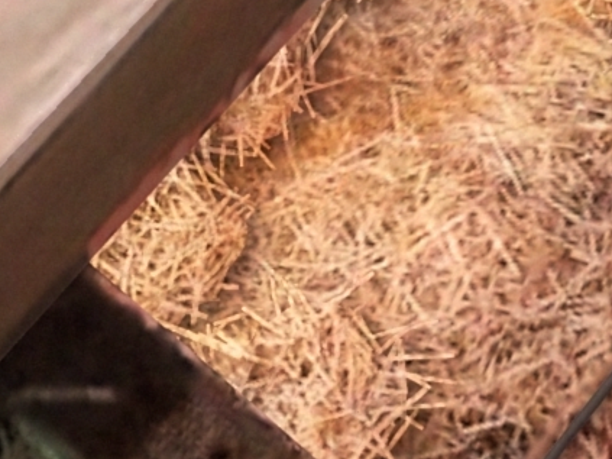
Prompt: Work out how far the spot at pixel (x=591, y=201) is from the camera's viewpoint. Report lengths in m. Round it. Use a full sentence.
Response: The estimated depth of the spot at pixel (x=591, y=201) from the camera is 0.92 m.

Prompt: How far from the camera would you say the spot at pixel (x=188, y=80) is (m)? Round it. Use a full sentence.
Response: The spot at pixel (x=188, y=80) lies at roughly 0.20 m from the camera.

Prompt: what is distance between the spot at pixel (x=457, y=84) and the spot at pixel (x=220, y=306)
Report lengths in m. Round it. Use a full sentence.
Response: Measured point to point, the spot at pixel (x=457, y=84) and the spot at pixel (x=220, y=306) are 0.24 m apart.

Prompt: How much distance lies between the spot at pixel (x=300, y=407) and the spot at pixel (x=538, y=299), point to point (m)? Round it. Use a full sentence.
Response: The actual distance between the spot at pixel (x=300, y=407) and the spot at pixel (x=538, y=299) is close to 0.17 m.

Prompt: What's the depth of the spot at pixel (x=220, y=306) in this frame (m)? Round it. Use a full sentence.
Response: The spot at pixel (x=220, y=306) appears at a camera distance of 1.01 m.

